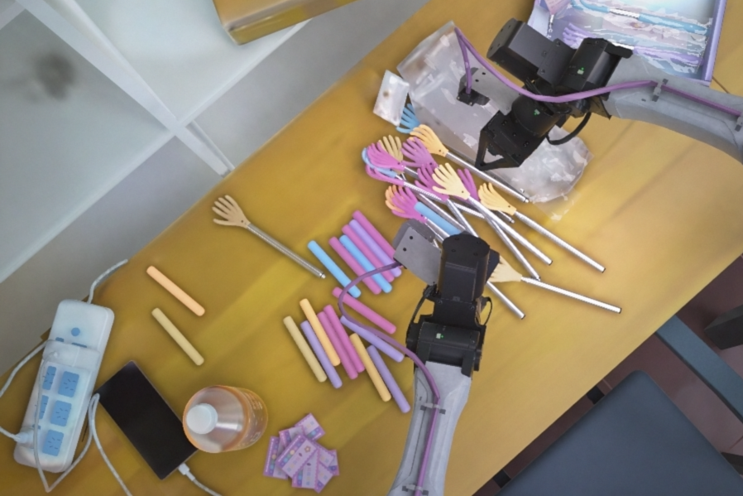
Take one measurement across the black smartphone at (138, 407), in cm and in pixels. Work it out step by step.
True size ≈ 16.6 cm
Endpoints: (112, 375), (182, 463)
Size in pixels = √((182 − 112)² + (463 − 375)²) = 112 px
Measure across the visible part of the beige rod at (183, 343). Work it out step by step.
True size ≈ 10.9 cm
Endpoints: (153, 309), (201, 363)
Size in pixels = √((201 − 153)² + (363 − 309)²) = 72 px
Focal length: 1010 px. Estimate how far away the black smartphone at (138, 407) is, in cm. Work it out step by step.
Distance = focal length × true size / size in pixels = 1010 × 16.6 / 112 = 149.7 cm
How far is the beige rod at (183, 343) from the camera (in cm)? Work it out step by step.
Distance = focal length × true size / size in pixels = 1010 × 10.9 / 72 = 152.9 cm
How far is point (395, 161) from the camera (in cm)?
149.3
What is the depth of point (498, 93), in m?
1.277
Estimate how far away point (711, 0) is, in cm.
151.7
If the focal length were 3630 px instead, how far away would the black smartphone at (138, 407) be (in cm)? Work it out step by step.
Distance = focal length × true size / size in pixels = 3630 × 16.6 / 112 = 538.0 cm
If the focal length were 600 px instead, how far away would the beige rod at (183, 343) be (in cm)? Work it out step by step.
Distance = focal length × true size / size in pixels = 600 × 10.9 / 72 = 90.8 cm
